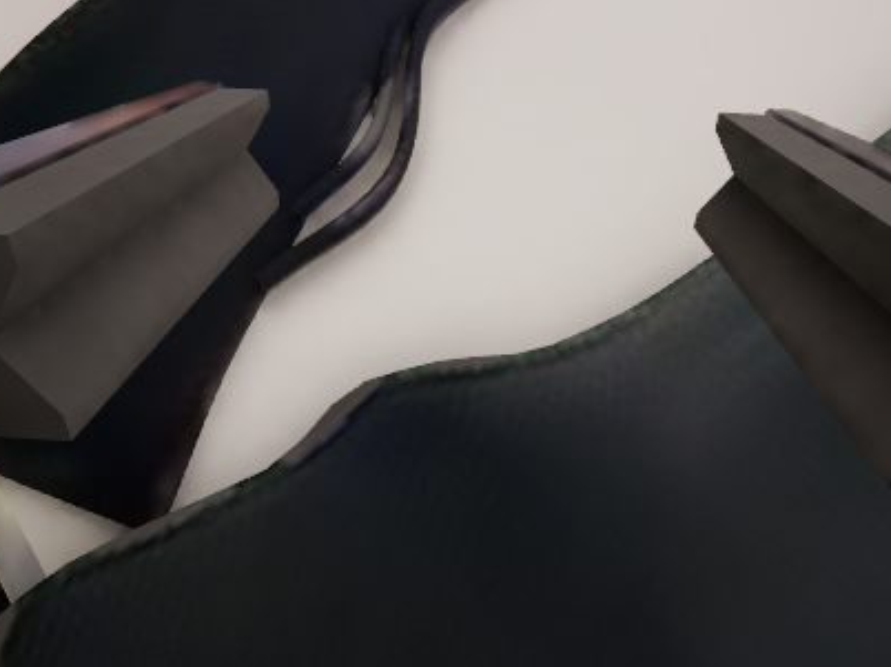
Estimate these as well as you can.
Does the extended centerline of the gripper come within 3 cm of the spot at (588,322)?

No

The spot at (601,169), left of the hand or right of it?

The spot at (601,169)? right.

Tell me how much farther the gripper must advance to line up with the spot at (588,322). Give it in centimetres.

Roughly 5.5 cm.

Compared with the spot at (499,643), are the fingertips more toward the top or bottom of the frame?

The fingertips are nearer the top of the frame than the spot at (499,643).

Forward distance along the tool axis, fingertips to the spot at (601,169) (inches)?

Approximately 3.9 in.

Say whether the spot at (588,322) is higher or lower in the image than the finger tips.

The spot at (588,322) is lower in the image.

